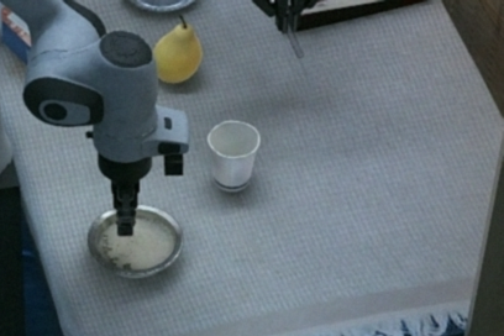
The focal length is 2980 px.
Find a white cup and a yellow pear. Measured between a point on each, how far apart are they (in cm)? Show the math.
White cup: pixel (235, 171), depth ≈ 430.2 cm
Yellow pear: pixel (185, 53), depth ≈ 444.3 cm
Gap across the image ≈ 19.1 cm
Depth gap = 444.3 - 430.2 = 14.1 cm
Distance = √(gap across the image² + depth gap²) = √(19.1² + 14.1²) = 23.7 cm
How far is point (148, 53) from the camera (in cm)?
393.9
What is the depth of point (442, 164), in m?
4.372
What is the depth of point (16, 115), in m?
4.459
